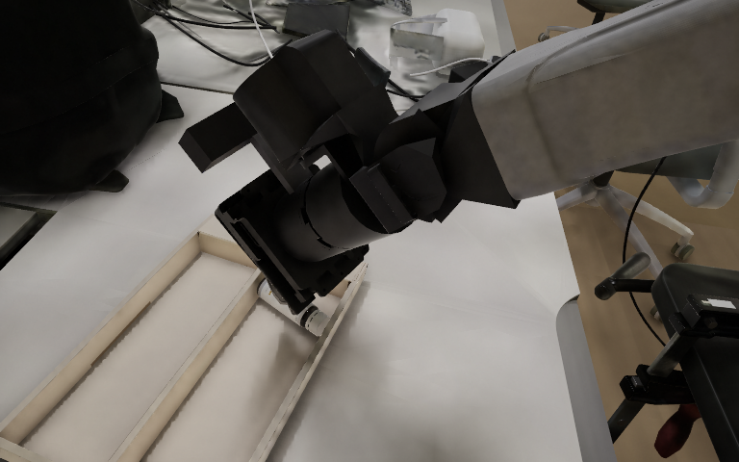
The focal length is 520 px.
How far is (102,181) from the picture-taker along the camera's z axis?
0.620 m

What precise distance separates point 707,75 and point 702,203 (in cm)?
145.8

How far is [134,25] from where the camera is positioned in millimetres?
678

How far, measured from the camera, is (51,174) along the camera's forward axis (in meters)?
0.576

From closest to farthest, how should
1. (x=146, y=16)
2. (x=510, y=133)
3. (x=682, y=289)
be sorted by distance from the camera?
(x=510, y=133)
(x=682, y=289)
(x=146, y=16)

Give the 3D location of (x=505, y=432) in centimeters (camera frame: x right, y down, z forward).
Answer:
(11.3, 16.8, 43.0)

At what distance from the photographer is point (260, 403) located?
16.73 inches

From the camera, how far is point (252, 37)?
3.363 ft

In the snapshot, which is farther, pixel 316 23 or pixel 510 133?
pixel 316 23

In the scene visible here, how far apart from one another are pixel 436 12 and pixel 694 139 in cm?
119.6

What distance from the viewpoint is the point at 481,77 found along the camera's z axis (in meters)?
0.260

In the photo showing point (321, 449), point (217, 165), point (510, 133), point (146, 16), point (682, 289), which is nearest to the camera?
point (510, 133)

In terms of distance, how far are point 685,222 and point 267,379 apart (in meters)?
1.997

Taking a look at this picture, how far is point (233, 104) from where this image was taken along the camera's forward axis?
0.342 m

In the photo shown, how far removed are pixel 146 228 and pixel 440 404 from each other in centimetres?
36.6

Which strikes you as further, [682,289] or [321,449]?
[682,289]

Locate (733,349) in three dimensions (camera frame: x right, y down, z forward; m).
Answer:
(0.315, 0.103, 0.448)

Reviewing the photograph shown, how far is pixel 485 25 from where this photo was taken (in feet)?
4.045

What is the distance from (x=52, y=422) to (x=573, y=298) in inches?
19.66

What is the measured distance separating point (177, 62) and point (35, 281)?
530mm

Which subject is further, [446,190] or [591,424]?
[591,424]

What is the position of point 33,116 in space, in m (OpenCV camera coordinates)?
(-0.356, -0.121, 0.548)

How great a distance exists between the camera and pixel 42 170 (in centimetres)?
57.0
